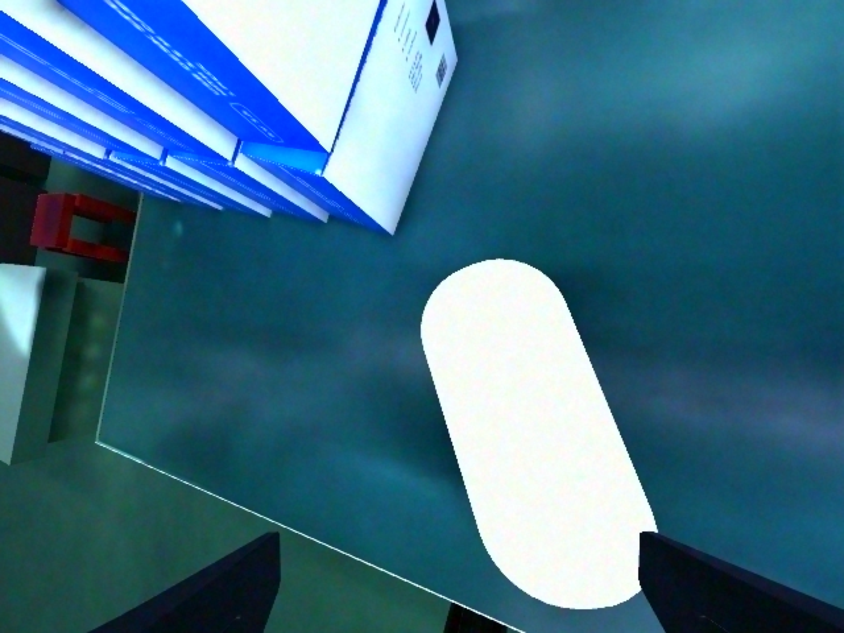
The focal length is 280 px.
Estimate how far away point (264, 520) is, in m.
1.218
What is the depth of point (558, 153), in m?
0.236
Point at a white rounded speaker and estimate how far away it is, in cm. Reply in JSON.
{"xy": [488, 339], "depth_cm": 15.2}
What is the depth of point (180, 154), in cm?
22.8
